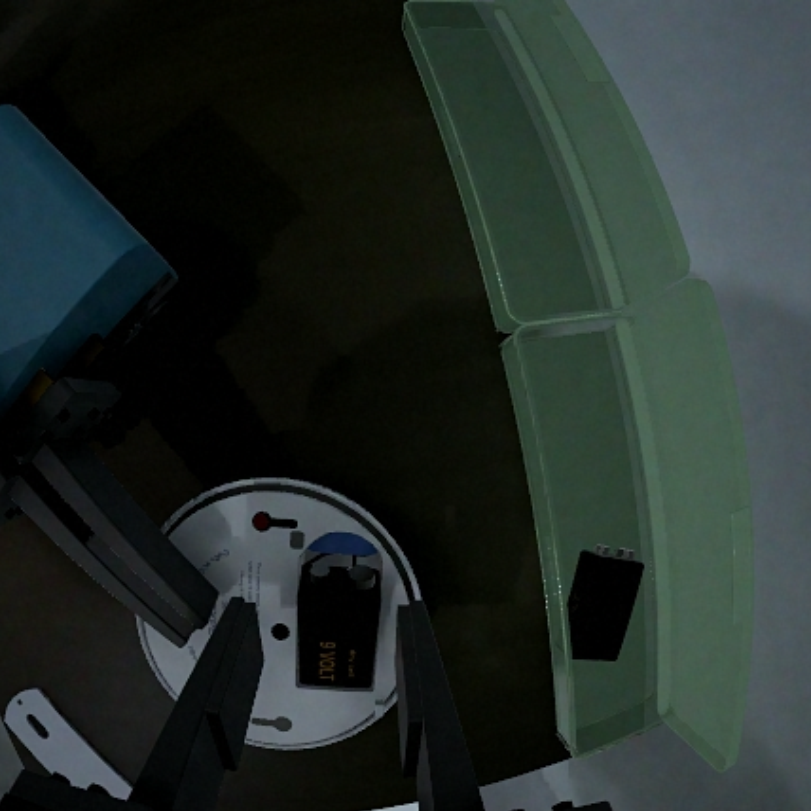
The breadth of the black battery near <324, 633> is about 25 mm.
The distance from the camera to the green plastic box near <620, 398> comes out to 185 mm.
